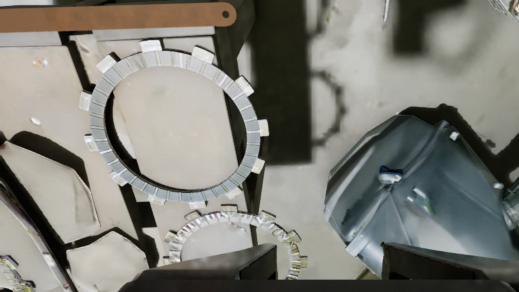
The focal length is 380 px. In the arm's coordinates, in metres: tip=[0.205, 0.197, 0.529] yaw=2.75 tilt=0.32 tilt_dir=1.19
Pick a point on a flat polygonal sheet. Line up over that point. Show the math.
Flat polygonal sheet: pixel (43, 191)
Where the gripper would land: (307, 19)
Error right in the picture ≈ -0.192 m
Error up in the picture ≈ -0.049 m
Picture right, in the arm's axes = (cos(yaw), sin(yaw)) = (cos(2.75), sin(2.75)) = (-0.924, 0.382)
Picture up, in the arm's axes = (-sin(yaw), cos(yaw)) = (-0.382, -0.924)
Move = error right × picture right + error up × picture up = -0.192 × (-0.924, 0.382) + (-0.049) × (-0.382, -0.924) = (0.196, -0.028) m
Goal = tip + move = (0.205, 0.197) + (0.196, -0.028) = (0.401, 0.169) m
Distance to move = √(0.196² + (-0.028)²) = 0.198 m
Lined up before moving (within 0.02 m)? 0.198 ≥ 0.02, so no
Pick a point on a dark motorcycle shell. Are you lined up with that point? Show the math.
Dark motorcycle shell: pixel (391, 200)
Where the gripper would land: (307, 19)
Error right in the picture ≈ 0.111 m
Error up in the picture ≈ -0.200 m
Picture right, in the arm's axes = (cos(yaw), sin(yaw)) = (cos(2.75), sin(2.75)) = (-0.924, 0.382)
Picture up, in the arm's axes = (-sin(yaw), cos(yaw)) = (-0.382, -0.924)
Move = error right × picture right + error up × picture up = 0.111 × (-0.924, 0.382) + (-0.200) × (-0.382, -0.924) = (-0.026, 0.227) m
Goal = tip + move = (0.205, 0.197) + (-0.026, 0.227) = (0.179, 0.424) m
Distance to move = √((-0.026)² + 0.227²) = 0.228 m
Lined up (within 0.02 m)? 0.228 ≥ 0.02, so no
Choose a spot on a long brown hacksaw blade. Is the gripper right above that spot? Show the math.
Long brown hacksaw blade: pixel (49, 18)
Where the gripper would land: (307, 19)
Error right in the picture ≈ -0.150 m
Error up in the picture ≈ 0.061 m
Picture right, in the arm's axes = (cos(yaw), sin(yaw)) = (cos(2.75), sin(2.75)) = (-0.924, 0.382)
Picture up, in the arm's axes = (-sin(yaw), cos(yaw)) = (-0.382, -0.924)
Move = error right × picture right + error up × picture up = -0.150 × (-0.924, 0.382) + 0.061 × (-0.382, -0.924) = (0.115, -0.114) m
Goal = tip + move = (0.205, 0.197) + (0.115, -0.114) = (0.320, 0.083) m
Distance to move = √(0.115² + (-0.114)²) = 0.162 m
Lined up (within 0.02 m)? 0.162 ≥ 0.02, so no
